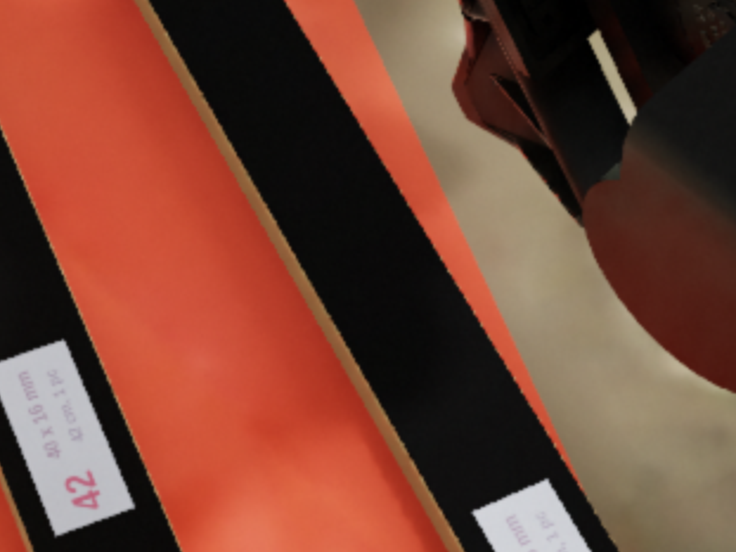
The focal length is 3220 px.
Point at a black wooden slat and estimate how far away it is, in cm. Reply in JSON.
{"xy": [249, 65], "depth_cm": 101.6}
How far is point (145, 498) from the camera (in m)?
0.927
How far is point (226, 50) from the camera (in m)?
1.020
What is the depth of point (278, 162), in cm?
99.4
